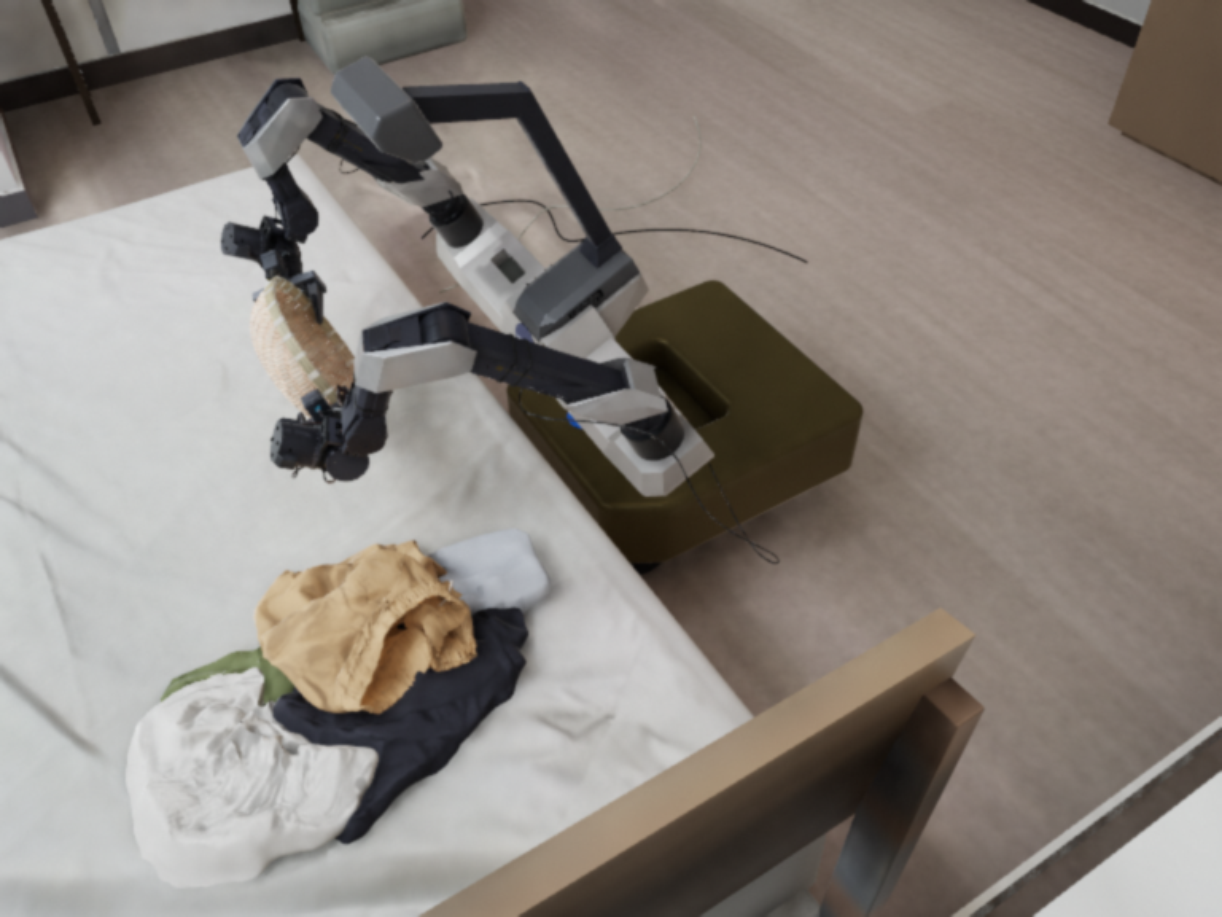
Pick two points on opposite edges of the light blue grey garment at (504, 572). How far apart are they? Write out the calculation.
True size ≈ 13.4 cm
Edge pixels: (455, 590), (540, 561)
Size in the image = √((540 - 455)² + (590 - 561)²) = 90 px
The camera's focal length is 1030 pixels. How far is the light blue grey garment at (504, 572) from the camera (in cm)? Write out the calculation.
Distance = focal length · true size / size in the image = 1030 · 13.4 / 90 = 153.4 cm
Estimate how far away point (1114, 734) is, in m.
1.819
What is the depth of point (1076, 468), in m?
2.262
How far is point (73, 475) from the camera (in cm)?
175.0
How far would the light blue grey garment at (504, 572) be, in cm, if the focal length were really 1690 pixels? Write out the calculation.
Distance = focal length · true size / size in the image = 1690 · 13.4 / 90 = 251.6 cm
